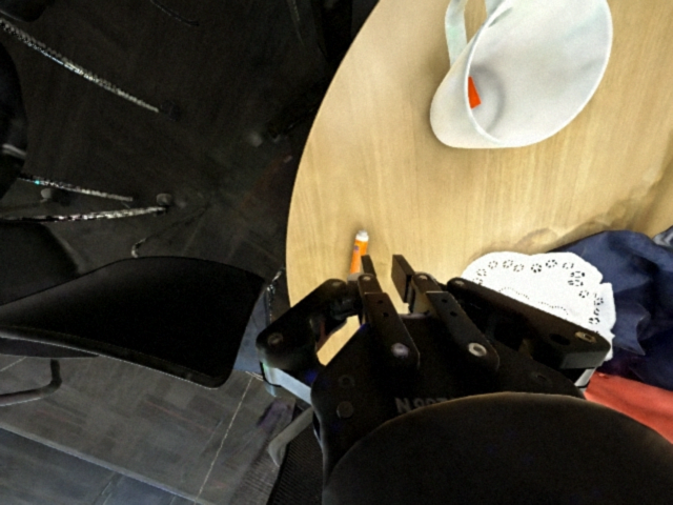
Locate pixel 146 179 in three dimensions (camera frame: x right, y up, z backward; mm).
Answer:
(-871, 335, -941)

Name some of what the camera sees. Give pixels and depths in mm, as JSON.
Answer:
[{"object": "white mug", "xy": [541, 39], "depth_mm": 162}, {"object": "black chair", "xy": [195, 311], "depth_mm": 374}]

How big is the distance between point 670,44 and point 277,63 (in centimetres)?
96.4

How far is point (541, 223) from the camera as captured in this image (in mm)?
263

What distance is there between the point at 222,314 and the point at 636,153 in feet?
2.096

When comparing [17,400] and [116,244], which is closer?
[17,400]

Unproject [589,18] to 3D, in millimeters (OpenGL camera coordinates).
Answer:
(168, 156, -137)

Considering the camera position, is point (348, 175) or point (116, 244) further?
point (116, 244)

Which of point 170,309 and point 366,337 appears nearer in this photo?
point 366,337

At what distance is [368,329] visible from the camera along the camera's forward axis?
87 mm

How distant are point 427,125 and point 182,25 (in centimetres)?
110.0

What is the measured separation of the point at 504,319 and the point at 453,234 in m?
0.199

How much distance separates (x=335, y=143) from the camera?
23.8 cm

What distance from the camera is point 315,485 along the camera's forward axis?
0.655 metres

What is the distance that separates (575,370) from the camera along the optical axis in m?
0.074

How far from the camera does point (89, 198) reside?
3.198 feet

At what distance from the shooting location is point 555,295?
279 millimetres

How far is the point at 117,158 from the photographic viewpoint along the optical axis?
2.997ft
